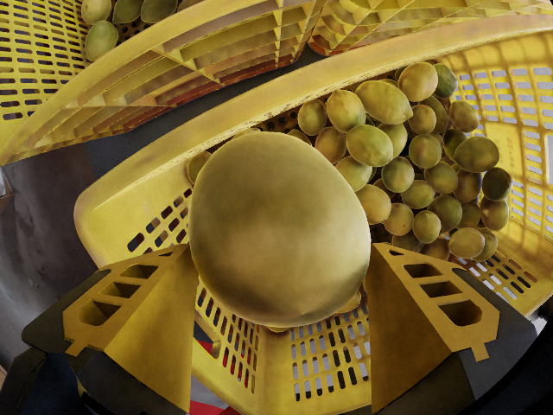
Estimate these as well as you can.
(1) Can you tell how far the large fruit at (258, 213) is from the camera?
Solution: about 6.8 cm
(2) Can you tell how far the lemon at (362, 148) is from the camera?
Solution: about 28.3 cm
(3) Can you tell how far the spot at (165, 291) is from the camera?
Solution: about 6.9 cm
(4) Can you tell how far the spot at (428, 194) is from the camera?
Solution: about 33.2 cm
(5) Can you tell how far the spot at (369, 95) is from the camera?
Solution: about 28.1 cm
